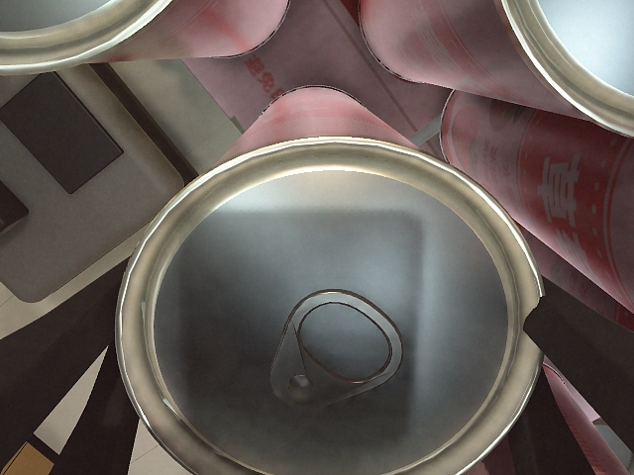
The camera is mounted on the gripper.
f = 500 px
Depth check: is the point at x=218, y=137 in front of the point at x=305, y=428 from the camera's point of view? Return a boolean. false
What's the camera depth reading for the point at x=540, y=37? (Unit: metres) I'd estimate 0.080 m.
What's the depth to the point at x=91, y=311? (Unit: metres) 0.085 m from the camera.
What's the distance between the point at x=218, y=137 and the point at x=139, y=29? (Unit: metres) Somewhere around 1.129 m.
How far is the point at x=139, y=29 from where the picture was taken? (Unit: metres) Maybe 0.074 m.
Estimate how far the point at x=403, y=175 lies from the point at x=305, y=428 in the physical scene. (Unit: metres) That's roughly 0.054 m.
Length of the straight line joining the point at x=91, y=311 and the point at x=540, y=37? (Unit: metres) Looks like 0.087 m.
